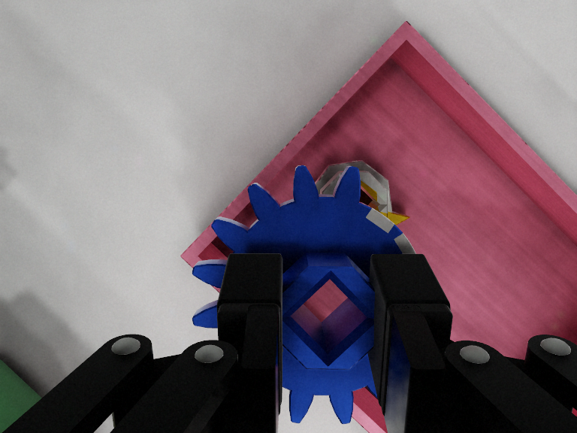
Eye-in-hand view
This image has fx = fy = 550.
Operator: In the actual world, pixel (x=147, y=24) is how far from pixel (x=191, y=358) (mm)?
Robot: 110
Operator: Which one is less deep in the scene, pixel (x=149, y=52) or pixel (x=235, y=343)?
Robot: pixel (x=235, y=343)
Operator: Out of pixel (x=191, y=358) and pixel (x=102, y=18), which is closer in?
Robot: pixel (x=191, y=358)
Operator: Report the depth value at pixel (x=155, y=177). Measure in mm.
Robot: 152
